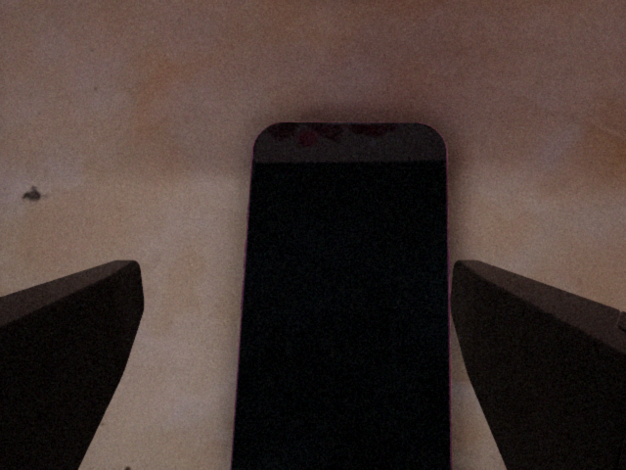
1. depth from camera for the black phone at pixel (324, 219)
7.6 in
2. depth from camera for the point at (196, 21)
9.6 in
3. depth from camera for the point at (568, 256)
8.2 in
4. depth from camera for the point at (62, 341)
2.9 in
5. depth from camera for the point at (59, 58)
9.7 in
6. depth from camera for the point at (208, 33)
9.5 in
